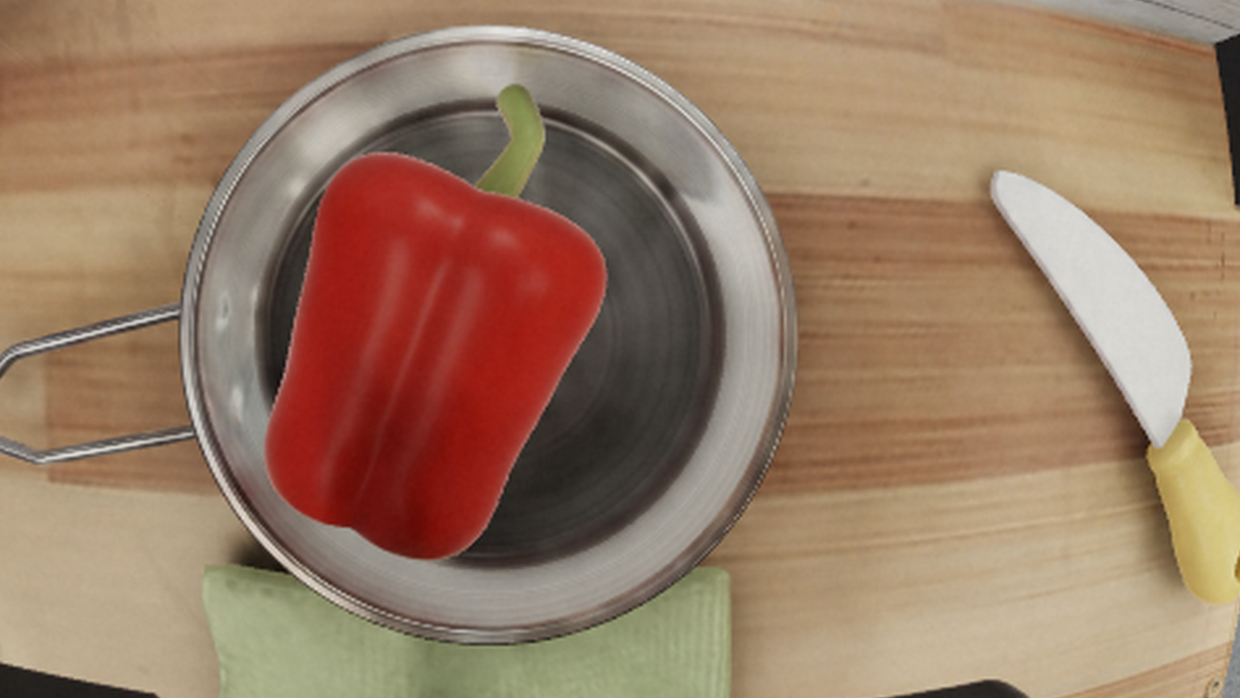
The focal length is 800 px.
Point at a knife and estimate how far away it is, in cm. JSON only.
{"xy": [1125, 326], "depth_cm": 15.0}
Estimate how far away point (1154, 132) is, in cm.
15.9
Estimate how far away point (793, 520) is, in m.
0.151
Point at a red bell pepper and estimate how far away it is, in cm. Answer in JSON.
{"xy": [441, 318], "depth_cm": 10.3}
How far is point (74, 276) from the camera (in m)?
0.146
